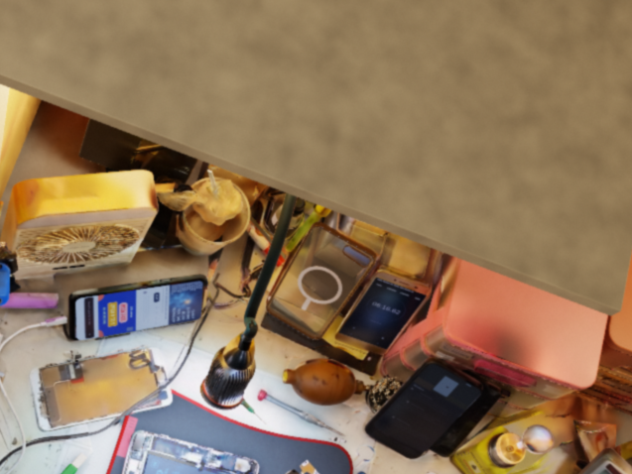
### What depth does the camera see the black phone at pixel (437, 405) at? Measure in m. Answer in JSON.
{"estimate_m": 1.42}

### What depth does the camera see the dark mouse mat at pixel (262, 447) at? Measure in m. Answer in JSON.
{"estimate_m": 1.45}

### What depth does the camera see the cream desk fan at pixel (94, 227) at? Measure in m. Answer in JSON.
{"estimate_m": 1.33}

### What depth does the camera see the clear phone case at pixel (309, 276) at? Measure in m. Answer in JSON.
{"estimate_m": 1.45}

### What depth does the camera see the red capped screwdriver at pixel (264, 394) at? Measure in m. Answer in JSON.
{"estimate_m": 1.46}

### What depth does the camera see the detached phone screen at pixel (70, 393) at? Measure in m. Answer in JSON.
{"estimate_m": 1.40}

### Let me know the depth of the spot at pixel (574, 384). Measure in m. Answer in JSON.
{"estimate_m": 1.36}

